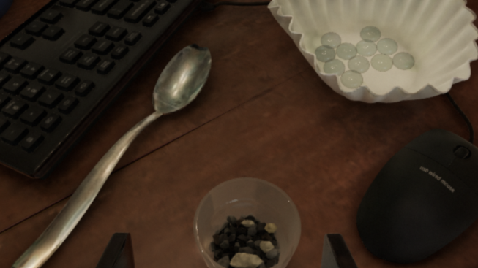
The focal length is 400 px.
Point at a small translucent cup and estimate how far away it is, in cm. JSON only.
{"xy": [264, 194], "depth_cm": 21.5}
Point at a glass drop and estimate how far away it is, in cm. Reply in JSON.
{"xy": [367, 51], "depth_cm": 33.7}
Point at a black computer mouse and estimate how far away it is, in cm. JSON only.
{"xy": [435, 195], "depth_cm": 23.3}
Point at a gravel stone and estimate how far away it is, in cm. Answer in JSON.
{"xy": [214, 248], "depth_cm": 22.2}
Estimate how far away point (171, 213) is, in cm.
26.8
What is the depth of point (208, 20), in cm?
38.3
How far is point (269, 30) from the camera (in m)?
0.37
